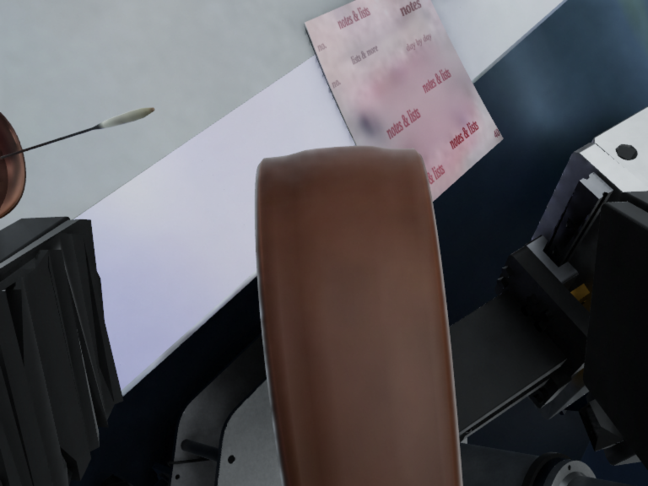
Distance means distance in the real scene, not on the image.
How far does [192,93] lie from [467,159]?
0.33 m

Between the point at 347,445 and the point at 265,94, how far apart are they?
45.9 centimetres

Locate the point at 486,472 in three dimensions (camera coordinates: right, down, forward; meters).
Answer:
(0.214, 0.304, 0.790)

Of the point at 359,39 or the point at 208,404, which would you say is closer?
the point at 359,39

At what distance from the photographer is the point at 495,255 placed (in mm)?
1906

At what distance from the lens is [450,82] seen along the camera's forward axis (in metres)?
0.65

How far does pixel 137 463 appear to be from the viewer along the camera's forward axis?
113.0cm

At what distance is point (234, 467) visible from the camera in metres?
0.91

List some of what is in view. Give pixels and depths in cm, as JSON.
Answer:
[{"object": "thin stick", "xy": [111, 123], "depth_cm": 23.3}, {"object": "brown headband", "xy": [356, 269], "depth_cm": 9.0}]

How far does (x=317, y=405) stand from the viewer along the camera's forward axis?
0.253ft

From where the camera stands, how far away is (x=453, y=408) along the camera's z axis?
77 millimetres

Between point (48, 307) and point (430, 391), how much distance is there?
0.155 feet

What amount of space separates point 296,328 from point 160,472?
42.86 inches

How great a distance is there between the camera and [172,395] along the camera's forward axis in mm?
1189

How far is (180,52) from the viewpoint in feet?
1.50

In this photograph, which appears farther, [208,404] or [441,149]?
[208,404]

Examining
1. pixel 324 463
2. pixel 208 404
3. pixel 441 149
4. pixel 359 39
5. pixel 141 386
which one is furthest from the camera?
pixel 141 386

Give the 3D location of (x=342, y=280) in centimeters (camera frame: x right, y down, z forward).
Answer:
(0.3, 0.6, 8.9)
